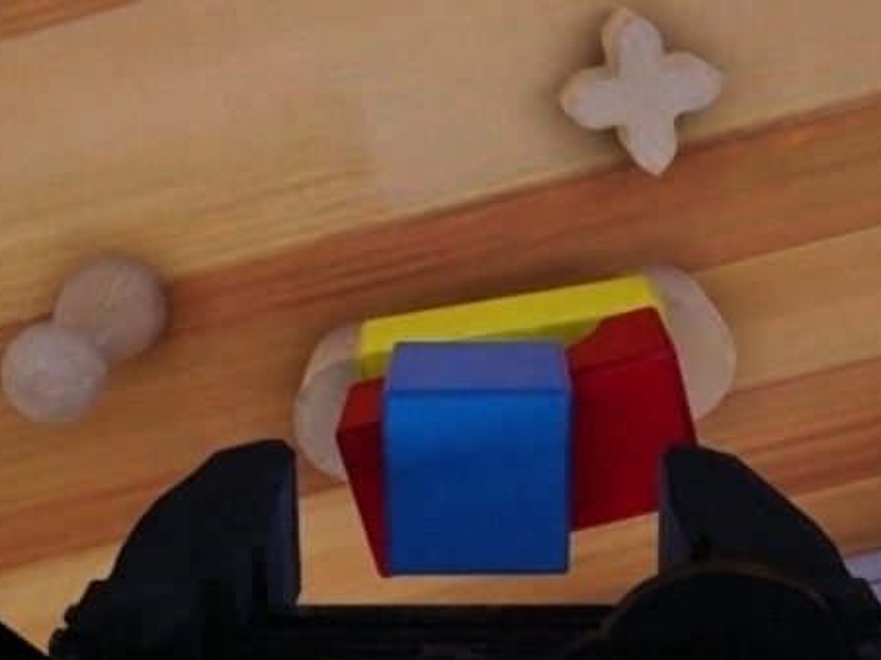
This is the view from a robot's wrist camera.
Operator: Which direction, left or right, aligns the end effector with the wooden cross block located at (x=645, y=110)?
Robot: right
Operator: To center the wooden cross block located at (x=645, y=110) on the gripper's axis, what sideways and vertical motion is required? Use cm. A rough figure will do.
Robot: 3 centimetres right and 5 centimetres up
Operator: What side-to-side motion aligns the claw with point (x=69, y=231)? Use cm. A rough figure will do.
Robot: 9 centimetres left
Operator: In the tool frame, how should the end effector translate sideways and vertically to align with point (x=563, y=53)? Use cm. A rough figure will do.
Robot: 2 centimetres right and 6 centimetres up
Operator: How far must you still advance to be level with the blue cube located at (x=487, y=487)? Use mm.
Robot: ~7 millimetres
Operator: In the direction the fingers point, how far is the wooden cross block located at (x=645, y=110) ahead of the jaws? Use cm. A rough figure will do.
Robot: ~10 centimetres
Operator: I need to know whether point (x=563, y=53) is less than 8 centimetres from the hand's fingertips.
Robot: no
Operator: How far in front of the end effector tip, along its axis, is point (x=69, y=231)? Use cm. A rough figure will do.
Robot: ~12 centimetres
